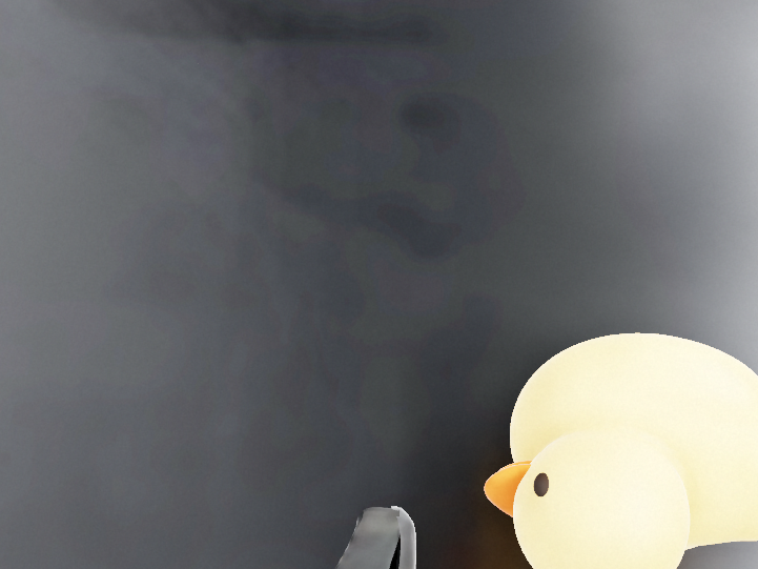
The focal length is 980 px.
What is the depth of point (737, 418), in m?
0.161
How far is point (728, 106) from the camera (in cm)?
23.9
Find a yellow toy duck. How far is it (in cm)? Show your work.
Location: (600, 450)
Edges: (582, 342), (682, 555)
Apparent size = √((682 - 582)² + (555 - 342)²) = 235 px
Real size ≈ 3.9 cm
Distance from the camera = focal length × real size / apparent size = 980 × 3.9 / 235 = 16.3 cm
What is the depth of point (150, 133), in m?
0.230
